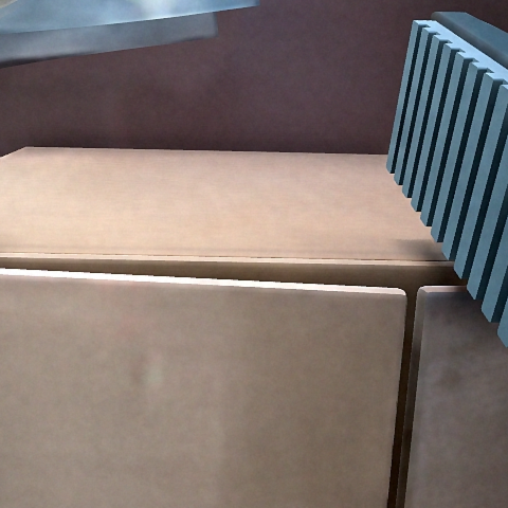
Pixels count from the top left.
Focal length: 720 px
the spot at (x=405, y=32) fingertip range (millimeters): 206
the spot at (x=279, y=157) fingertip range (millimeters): 164
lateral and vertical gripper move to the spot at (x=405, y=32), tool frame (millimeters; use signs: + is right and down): [93, 34]
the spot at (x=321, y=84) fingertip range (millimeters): 192
